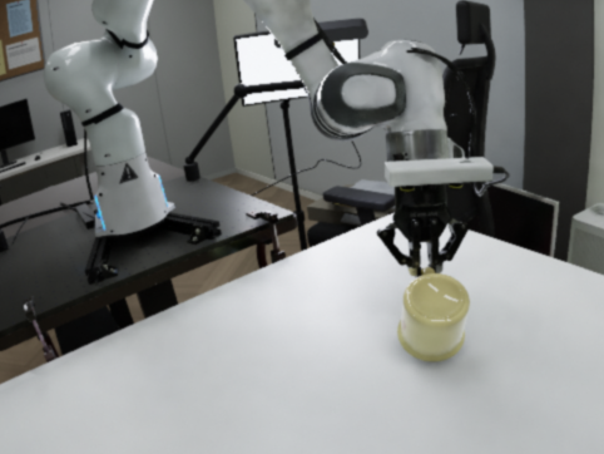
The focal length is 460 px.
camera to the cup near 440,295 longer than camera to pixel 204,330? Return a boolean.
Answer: false
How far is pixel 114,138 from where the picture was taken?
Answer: 84.6 cm
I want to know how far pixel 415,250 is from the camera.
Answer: 63.5 cm
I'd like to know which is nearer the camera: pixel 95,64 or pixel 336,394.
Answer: pixel 336,394
